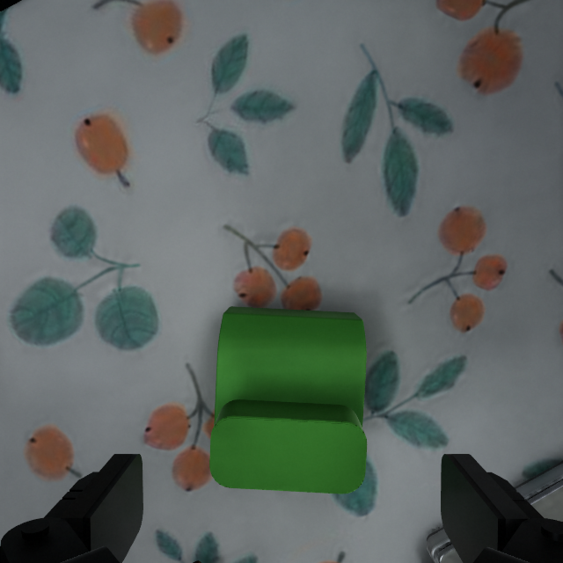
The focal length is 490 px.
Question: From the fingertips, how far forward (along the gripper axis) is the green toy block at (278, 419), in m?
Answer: 0.037m.

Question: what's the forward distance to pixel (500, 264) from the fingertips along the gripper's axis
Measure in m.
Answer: 0.096m.

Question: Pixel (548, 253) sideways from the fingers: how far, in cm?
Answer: 12.5cm to the right.

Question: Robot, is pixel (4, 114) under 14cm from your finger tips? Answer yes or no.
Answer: No.

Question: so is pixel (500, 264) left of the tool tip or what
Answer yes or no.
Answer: No.

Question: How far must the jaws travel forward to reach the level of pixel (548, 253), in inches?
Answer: 3.8in.

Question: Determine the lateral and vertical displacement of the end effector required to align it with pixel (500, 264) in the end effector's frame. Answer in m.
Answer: 0.102m to the right and 0.062m up.

